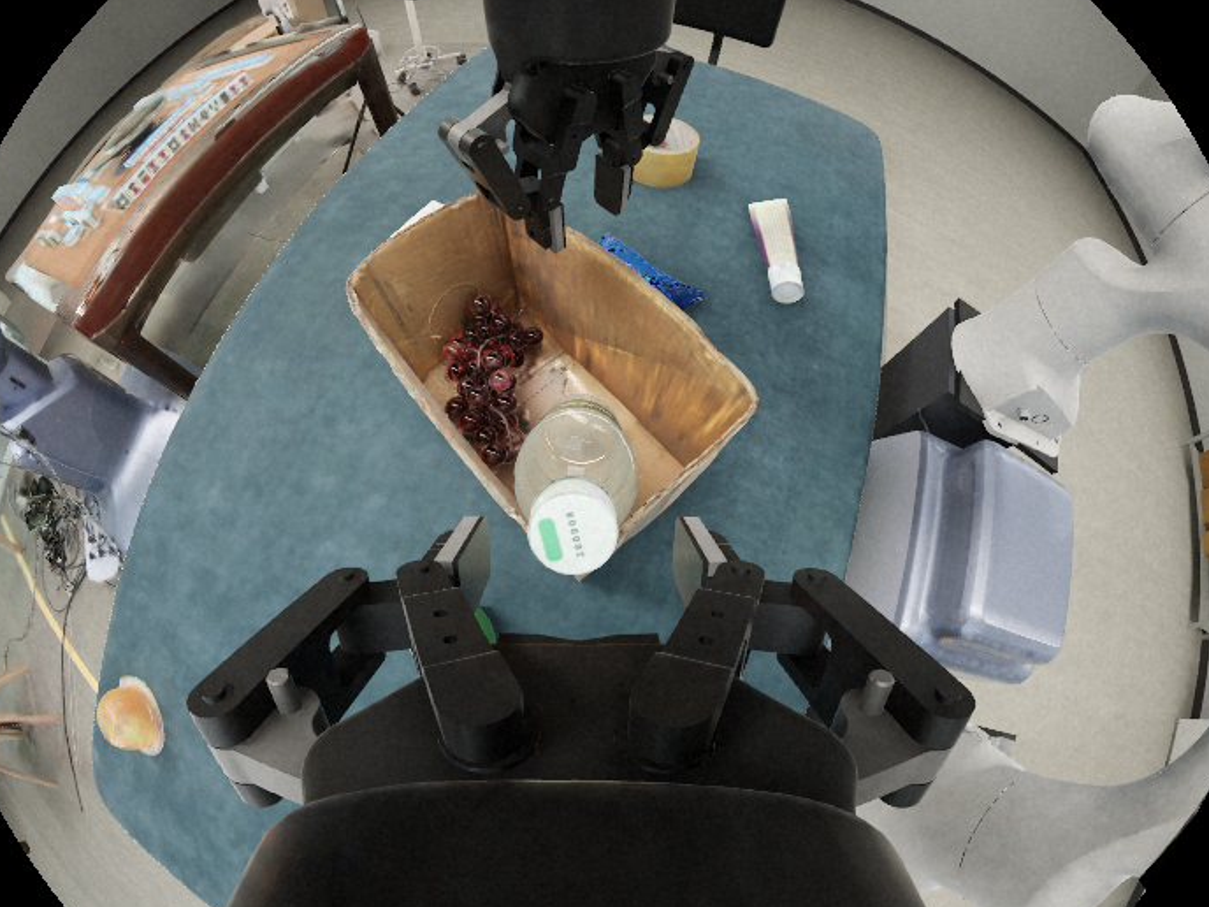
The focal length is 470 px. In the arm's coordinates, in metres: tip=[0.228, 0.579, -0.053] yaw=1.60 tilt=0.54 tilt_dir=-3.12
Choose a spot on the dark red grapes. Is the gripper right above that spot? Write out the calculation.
Dark red grapes: at (503, 433)
Where the gripper would land: (581, 551)
Error right in the picture ≈ -0.064 m
Error up in the picture ≈ 0.114 m
Picture right, in the arm's axes = (cos(yaw), sin(yaw)) = (cos(1.60), sin(1.60)) = (-0.029, 1.000)
Picture up, in the arm's axes = (-sin(yaw), cos(yaw)) = (-1.000, -0.029)
Move = error right * picture right + error up * picture up = -0.064 * (-0.029, 1.000) + 0.114 * (-1.000, -0.029) = (-0.112, -0.067) m
Goal = tip + move = (0.228, 0.579) + (-0.112, -0.067) = (0.116, 0.512) m
Length of the move = sqrt((-0.112)^2 + (-0.067)^2) = 0.131 m
Lined up (within 0.02 m)? 0.131 >= 0.02, so no
